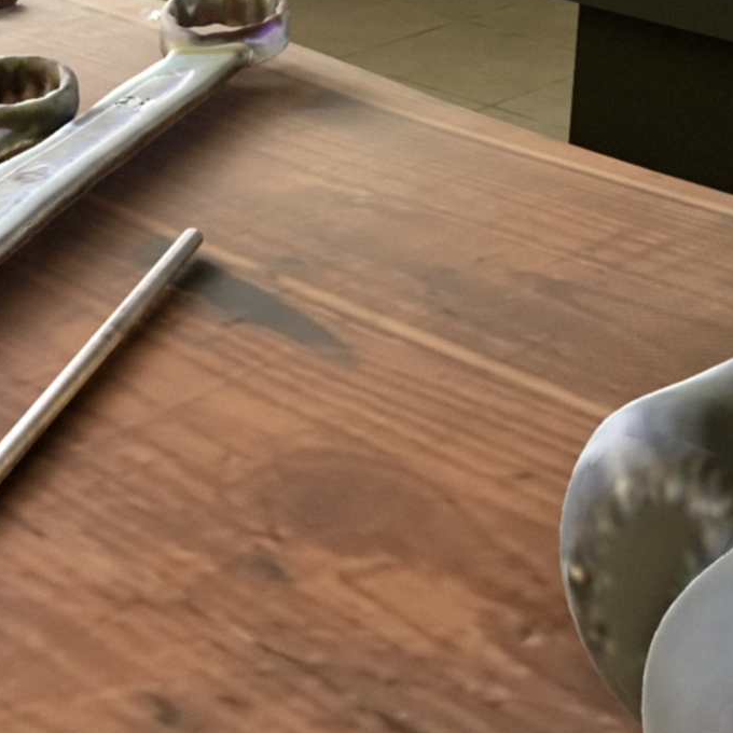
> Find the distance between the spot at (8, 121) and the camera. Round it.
~0.32 m
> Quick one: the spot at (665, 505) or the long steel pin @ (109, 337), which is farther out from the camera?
The long steel pin @ (109, 337)
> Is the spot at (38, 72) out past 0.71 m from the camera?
Nope
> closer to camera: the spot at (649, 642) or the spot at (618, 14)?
The spot at (649, 642)
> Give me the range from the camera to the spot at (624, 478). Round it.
~0.15 m
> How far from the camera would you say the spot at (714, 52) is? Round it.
~0.44 m
